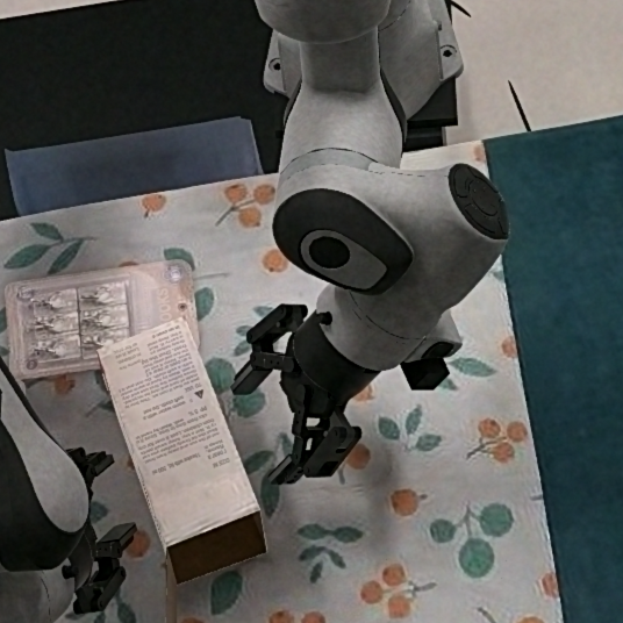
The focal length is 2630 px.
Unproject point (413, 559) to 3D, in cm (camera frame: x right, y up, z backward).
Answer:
(8.7, -21.3, -225.6)

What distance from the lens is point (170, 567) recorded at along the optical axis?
2.201 meters

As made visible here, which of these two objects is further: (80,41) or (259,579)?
(80,41)

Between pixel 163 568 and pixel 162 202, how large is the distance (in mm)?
370

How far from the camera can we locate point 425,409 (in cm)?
232.4

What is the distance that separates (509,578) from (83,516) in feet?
1.489

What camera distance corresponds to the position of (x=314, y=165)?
6.720ft

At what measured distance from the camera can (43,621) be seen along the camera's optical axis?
80.37 inches

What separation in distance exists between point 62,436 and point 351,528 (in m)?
0.277

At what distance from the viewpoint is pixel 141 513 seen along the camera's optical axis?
230.1 cm

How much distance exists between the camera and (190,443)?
7.296 feet

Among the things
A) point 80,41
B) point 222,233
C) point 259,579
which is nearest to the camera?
point 259,579

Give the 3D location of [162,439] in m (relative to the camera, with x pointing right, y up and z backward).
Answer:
(-0.127, -0.109, -2.228)

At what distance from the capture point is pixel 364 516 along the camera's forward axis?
2.280 meters

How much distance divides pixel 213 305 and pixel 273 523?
0.227m

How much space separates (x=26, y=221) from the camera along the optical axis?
2456 millimetres

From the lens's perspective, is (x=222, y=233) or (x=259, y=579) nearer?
(x=259, y=579)
